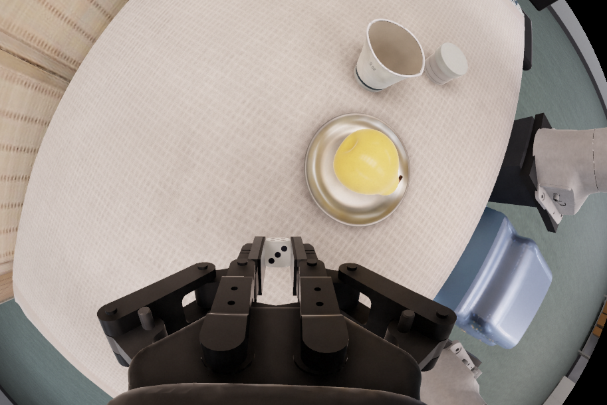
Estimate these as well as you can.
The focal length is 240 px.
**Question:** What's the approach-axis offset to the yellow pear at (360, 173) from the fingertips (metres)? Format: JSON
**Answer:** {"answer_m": 0.093}

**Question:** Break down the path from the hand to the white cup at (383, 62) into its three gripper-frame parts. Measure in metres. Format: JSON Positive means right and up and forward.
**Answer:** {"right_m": 0.144, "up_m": 0.193, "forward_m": 0.173}

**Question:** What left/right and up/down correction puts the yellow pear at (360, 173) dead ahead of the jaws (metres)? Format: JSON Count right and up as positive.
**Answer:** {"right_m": 0.081, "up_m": 0.043}

